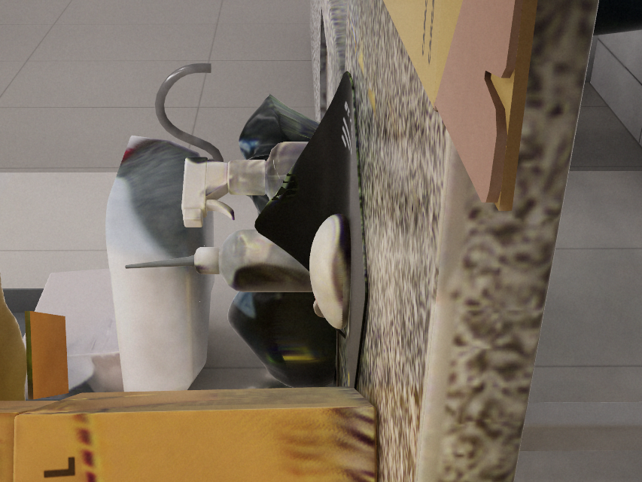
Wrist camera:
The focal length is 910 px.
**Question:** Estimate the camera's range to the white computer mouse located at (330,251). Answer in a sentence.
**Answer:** The camera sees the white computer mouse located at (330,251) at a depth of 68.9 centimeters.

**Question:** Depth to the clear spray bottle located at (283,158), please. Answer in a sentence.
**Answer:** The photo places the clear spray bottle located at (283,158) at a depth of 76.3 centimeters.

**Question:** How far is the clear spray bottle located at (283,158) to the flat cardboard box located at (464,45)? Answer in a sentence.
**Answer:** The direct distance between the clear spray bottle located at (283,158) and the flat cardboard box located at (464,45) works out to 53.5 centimeters.

